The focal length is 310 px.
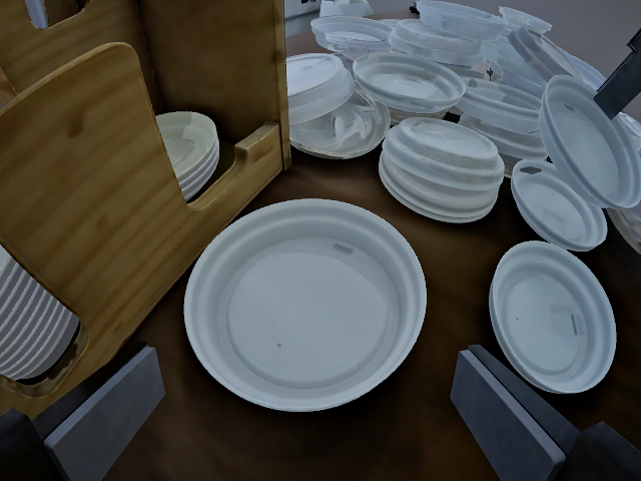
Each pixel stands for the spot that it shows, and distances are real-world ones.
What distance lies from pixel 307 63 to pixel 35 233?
20.5cm

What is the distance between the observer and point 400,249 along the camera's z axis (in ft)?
0.41

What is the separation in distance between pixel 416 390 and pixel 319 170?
137mm

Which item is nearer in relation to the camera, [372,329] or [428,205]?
[372,329]

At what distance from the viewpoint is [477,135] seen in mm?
181

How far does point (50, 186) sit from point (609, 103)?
0.914 feet

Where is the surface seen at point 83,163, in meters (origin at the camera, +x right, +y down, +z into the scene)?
(-0.071, -0.023, 0.072)

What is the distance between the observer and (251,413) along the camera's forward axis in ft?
0.34

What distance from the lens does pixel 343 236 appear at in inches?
5.66

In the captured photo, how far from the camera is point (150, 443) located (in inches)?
3.61

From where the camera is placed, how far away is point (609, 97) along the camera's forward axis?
4.73 inches

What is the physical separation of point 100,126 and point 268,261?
9.0cm

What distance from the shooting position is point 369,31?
0.937 ft

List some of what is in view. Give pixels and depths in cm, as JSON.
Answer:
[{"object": "white lid", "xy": [422, 148], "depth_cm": 15.7}]

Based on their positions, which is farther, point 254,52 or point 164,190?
point 254,52

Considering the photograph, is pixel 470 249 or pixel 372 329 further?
pixel 470 249

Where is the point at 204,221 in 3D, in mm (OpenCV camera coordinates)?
(-55, -9, 140)

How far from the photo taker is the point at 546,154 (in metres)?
0.19
